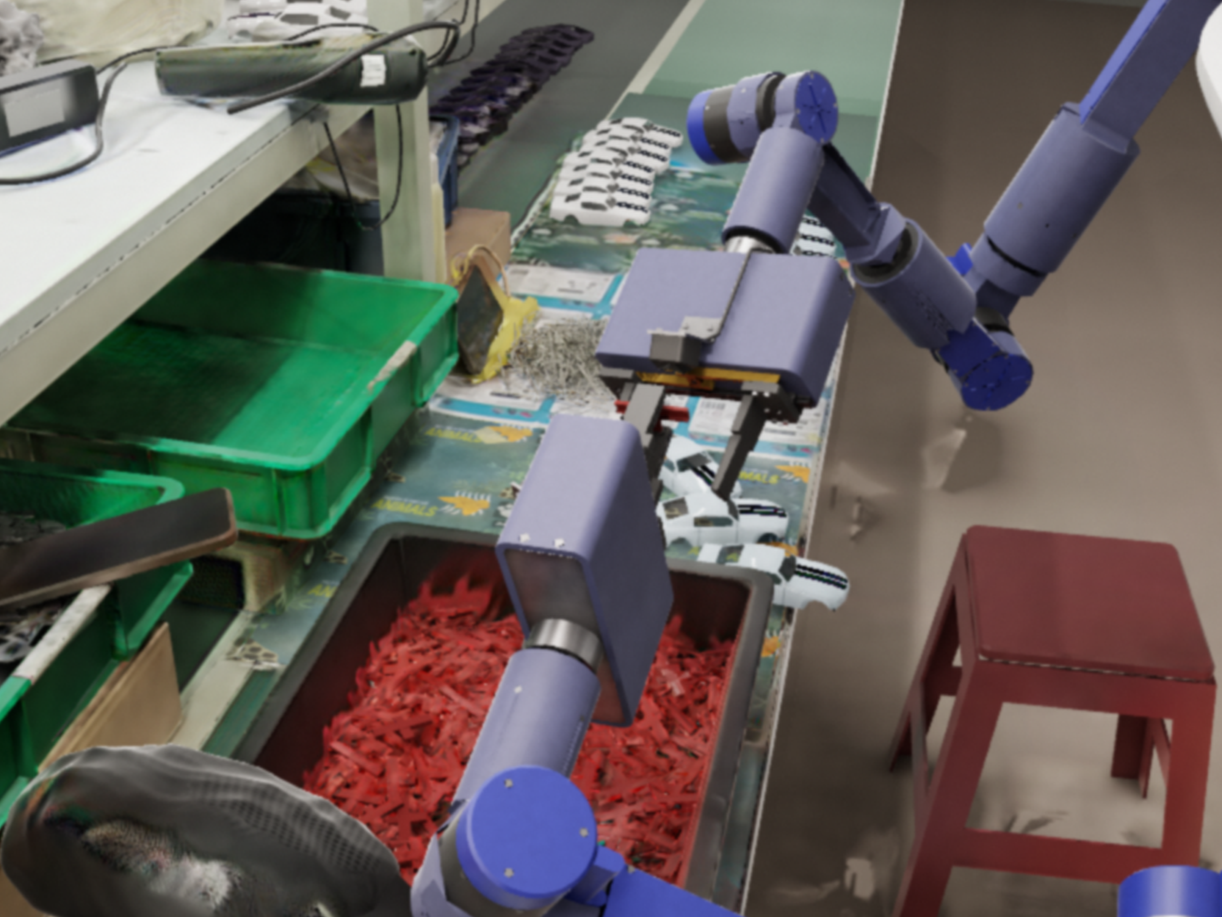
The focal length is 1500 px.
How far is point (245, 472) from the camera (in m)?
1.179
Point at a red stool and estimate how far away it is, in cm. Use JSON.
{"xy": [1099, 616], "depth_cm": 178.5}
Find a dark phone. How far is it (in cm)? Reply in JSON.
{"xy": [74, 563], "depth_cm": 96.7}
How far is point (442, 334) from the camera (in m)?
1.455
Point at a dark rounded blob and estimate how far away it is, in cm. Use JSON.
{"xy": [137, 845], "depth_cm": 76.0}
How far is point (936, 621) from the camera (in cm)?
203.6
